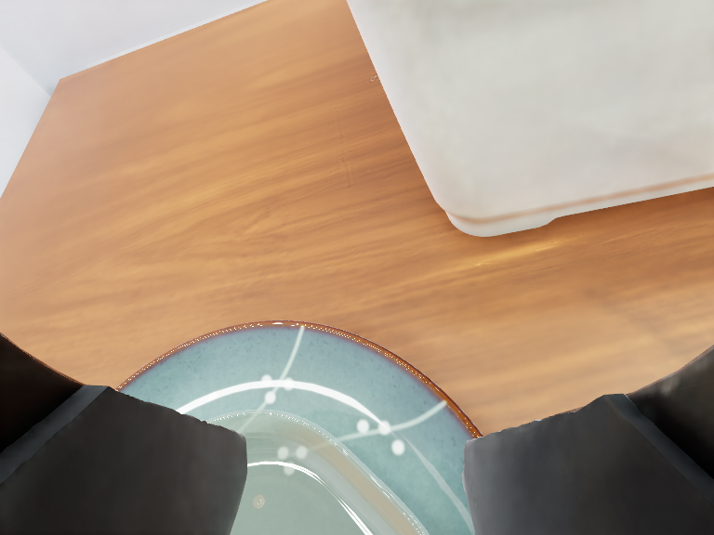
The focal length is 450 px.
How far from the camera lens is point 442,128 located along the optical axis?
18.1cm

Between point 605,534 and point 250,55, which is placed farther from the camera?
point 250,55

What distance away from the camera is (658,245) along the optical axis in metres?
0.226

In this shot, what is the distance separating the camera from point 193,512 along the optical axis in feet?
0.237

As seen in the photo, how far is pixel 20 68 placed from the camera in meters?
0.559

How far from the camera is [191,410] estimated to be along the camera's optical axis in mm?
201

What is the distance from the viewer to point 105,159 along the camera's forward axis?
16.84 inches

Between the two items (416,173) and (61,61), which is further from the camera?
(61,61)

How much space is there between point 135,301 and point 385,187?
0.630 ft

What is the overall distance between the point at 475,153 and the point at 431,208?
89 mm

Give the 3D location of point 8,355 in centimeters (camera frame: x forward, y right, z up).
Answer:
(3.8, -2.9, -0.7)

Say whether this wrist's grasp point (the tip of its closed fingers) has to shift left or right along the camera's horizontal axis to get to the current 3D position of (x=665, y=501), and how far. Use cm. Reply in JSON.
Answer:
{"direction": "right", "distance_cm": 2.7}

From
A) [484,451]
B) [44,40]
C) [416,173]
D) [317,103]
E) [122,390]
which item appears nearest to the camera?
[484,451]

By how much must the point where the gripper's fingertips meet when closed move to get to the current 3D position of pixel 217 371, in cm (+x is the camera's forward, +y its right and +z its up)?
(10.0, -6.3, -1.0)

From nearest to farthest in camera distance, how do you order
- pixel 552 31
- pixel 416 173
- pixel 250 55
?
pixel 552 31 → pixel 416 173 → pixel 250 55

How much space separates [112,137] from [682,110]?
0.466 meters

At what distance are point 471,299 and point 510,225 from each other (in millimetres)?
47

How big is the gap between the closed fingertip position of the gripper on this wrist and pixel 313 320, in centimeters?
16.3

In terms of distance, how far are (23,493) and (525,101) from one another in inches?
7.08

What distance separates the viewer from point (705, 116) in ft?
0.589

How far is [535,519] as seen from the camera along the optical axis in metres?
0.065

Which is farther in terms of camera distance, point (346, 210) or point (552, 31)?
point (346, 210)

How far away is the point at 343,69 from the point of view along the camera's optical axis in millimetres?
390

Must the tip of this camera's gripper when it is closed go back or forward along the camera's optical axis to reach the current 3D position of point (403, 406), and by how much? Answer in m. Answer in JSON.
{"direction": "forward", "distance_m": 0.067}

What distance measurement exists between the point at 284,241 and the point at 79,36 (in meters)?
0.449

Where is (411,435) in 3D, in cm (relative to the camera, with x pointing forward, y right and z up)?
(16.6, 2.0, -6.2)

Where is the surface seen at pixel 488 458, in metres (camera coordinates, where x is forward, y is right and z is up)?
(0.085, 0.025, -0.036)
